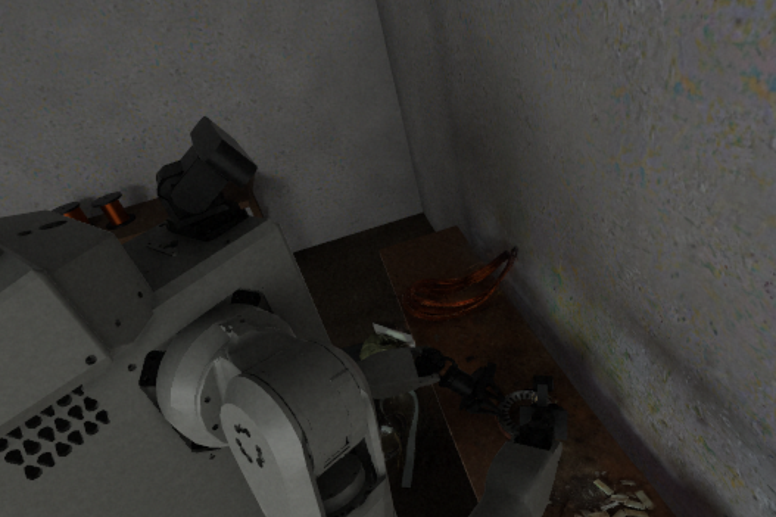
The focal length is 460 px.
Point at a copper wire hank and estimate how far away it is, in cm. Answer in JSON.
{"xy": [424, 283], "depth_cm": 171.6}
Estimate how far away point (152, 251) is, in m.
0.528
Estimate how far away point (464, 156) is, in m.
1.824
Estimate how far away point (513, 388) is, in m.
1.248
